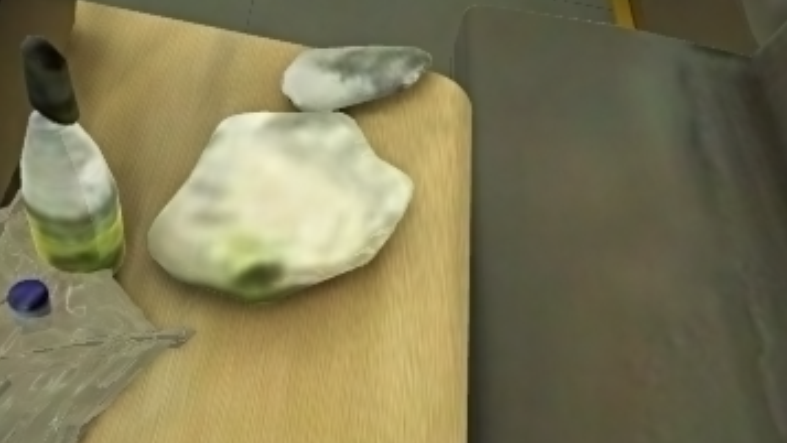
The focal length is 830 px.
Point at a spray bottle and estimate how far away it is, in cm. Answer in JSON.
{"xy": [56, 150], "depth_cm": 56.9}
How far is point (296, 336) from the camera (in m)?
0.69
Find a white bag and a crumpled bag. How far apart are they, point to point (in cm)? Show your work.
White bag: at (248, 195), depth ≈ 68.8 cm
Crumpled bag: at (345, 84), depth ≈ 83.7 cm
Gap across the image ≈ 13.1 cm
Depth gap = 83.7 - 68.8 = 14.9 cm
Total distance = √(gap across the image² + depth gap²) = √(13.1² + 14.9²) = 19.8 cm
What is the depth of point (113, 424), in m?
0.61
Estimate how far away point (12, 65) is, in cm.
60.1
